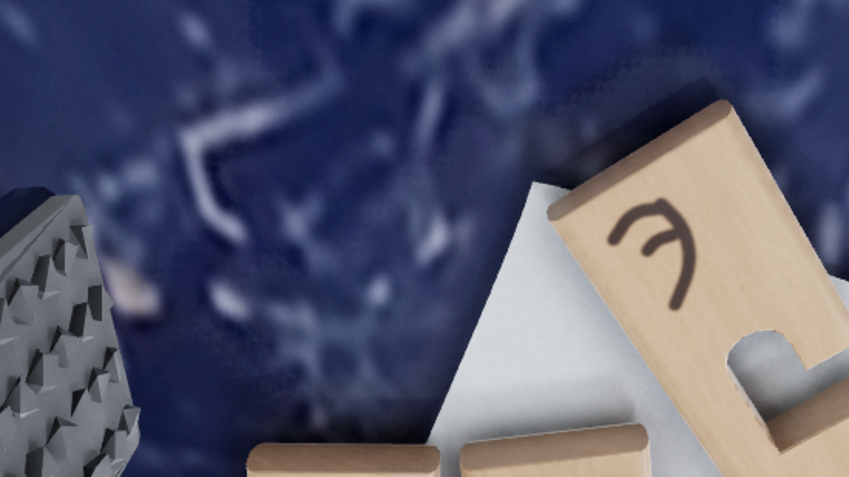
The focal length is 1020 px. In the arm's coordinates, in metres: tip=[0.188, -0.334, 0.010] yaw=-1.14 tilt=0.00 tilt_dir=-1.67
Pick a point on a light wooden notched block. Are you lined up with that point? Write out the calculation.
Light wooden notched block: at (825, 465)
Spot straight below the gripper: (543, 124)
Offset right in the picture ≈ 0.039 m
Offset up in the picture ≈ -0.053 m
Picture right, in the arm's axes = (cos(yaw), sin(yaw)) = (cos(-1.14), sin(-1.14)) = (0.418, -0.909)
Picture up, in the arm's axes = (-sin(yaw), cos(yaw)) = (0.909, 0.418)
Move = offset right * picture right + offset up * picture up = 0.039 * (0.418, -0.909) + (-0.053) * (0.909, 0.418) = (-0.032, -0.058) m
New position = tip + move = (0.188, -0.334) + (-0.032, -0.058) = (0.156, -0.392) m
Length of the move = sqrt((-0.032)^2 + (-0.058)^2) = 0.066 m
Lined up (within 0.02 m)? 0.066 >= 0.02, so no
